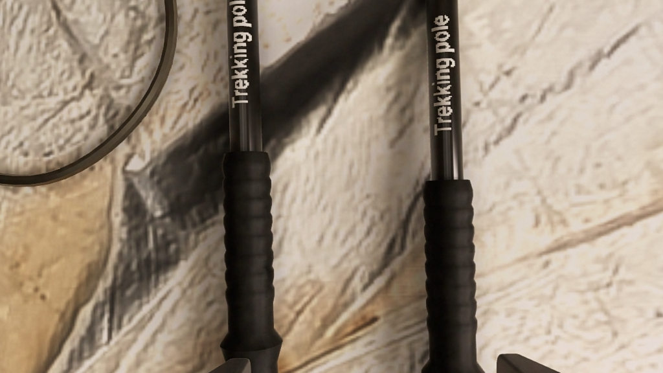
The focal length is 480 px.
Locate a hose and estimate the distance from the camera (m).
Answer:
(149, 98), 0.251 m

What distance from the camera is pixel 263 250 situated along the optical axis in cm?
23.2

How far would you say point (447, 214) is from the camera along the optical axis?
226 millimetres

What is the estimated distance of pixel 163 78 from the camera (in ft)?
0.824

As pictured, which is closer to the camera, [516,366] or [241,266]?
[516,366]

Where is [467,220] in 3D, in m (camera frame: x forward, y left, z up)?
(0.227, -0.064, -0.016)

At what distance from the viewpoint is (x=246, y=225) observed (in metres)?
0.228

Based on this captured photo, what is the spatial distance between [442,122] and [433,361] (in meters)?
0.115

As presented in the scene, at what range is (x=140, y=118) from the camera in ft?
0.827

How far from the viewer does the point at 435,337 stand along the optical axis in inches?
9.01

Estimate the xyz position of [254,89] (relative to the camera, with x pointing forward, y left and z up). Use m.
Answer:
(0.237, 0.038, 0.048)

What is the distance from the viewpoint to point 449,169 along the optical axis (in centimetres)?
23.0

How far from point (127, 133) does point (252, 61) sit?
7.8 centimetres

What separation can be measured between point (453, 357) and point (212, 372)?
0.524 feet

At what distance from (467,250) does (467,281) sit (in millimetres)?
15

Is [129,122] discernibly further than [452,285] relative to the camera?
Yes

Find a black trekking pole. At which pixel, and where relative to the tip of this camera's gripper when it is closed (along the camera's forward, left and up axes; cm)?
(454, 277), offset (12.1, -4.8, -0.1)

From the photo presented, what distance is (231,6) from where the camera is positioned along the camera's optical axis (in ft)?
0.779
